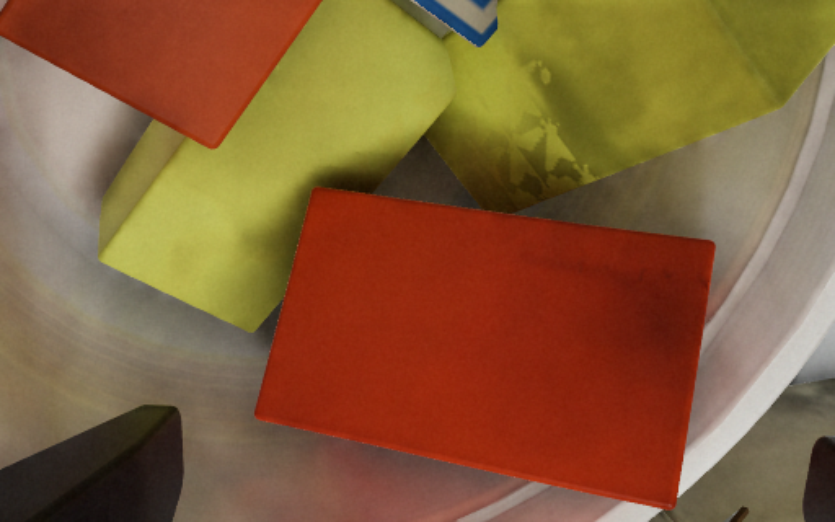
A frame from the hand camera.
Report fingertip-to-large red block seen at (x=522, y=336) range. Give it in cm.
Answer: About 2.3 centimeters from the large red block seen at (x=522, y=336).
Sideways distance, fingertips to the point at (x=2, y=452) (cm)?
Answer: About 6.3 centimeters to the left, I think.
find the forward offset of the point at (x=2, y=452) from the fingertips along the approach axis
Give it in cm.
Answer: Close to 1.0 centimeters.
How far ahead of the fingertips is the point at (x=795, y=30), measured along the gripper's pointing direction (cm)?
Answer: About 1.9 centimeters, forward only.
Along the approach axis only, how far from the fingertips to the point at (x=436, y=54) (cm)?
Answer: Close to 4.2 centimeters.
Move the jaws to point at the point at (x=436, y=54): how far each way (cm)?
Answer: 0.7 centimeters to the left and 4.2 centimeters up, then it's aligned.
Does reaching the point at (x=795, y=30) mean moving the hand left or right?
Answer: Right, that's it.
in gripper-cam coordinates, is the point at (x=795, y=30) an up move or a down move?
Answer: Shift up.
